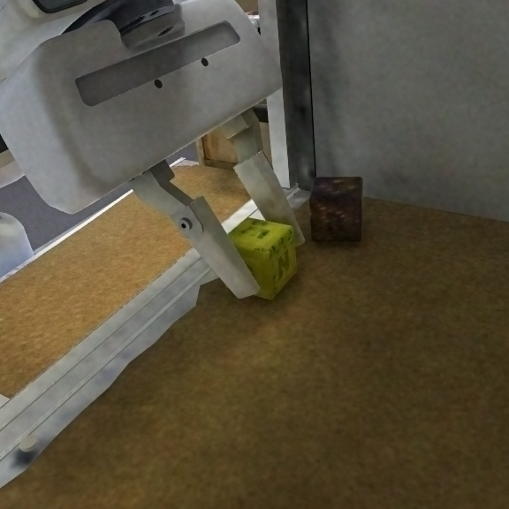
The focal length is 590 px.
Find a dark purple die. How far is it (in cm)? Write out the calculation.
Location: (339, 224)
Edges: (336, 176), (336, 241)
Size in the image = 241 - 176 = 65 px
Actual size: about 4.8 cm
Depth = focal length * actual size / size in the image = 590 * 4.8 / 65 = 43.6 cm
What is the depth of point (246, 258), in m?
0.365
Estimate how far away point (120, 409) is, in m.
0.308
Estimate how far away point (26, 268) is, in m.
0.895
